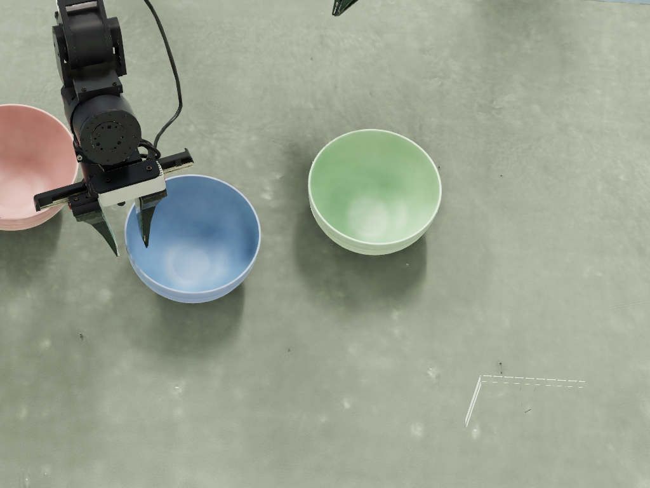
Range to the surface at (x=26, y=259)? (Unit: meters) roughly 2.37 m
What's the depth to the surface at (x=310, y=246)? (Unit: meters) roughly 2.41 m
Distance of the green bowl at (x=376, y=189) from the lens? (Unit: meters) roughly 2.44 m
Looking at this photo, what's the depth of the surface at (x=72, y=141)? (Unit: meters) roughly 2.36 m
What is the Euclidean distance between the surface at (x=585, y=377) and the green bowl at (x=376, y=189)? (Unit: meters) roughly 0.32 m
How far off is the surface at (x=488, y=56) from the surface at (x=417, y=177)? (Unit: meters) roughly 0.22 m
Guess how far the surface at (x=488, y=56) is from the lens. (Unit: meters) roughly 2.55 m
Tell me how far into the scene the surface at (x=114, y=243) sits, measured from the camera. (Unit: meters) roughly 2.28 m
